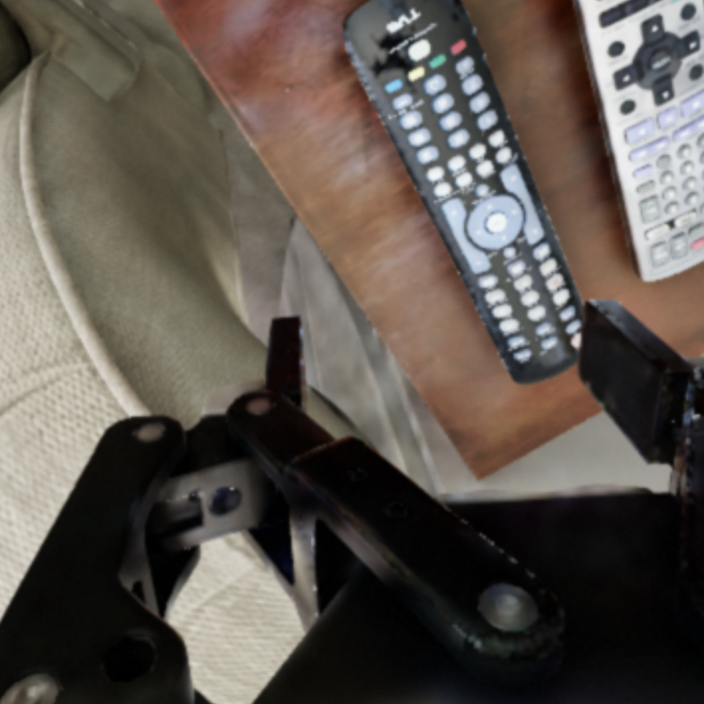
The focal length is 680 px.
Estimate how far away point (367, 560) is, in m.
0.084
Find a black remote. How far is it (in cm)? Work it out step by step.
Position in the image: (486, 163)
Edge pixels: (422, 204), (523, 153)
Size in pixels = sqrt((523 - 422)^2 + (204 - 153)^2) = 113 px
True size ≈ 4.8 cm
Distance from the camera = focal length * true size / size in pixels = 680 * 4.8 / 113 = 28.9 cm
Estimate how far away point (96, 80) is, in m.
0.525
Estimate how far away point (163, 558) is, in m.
0.116
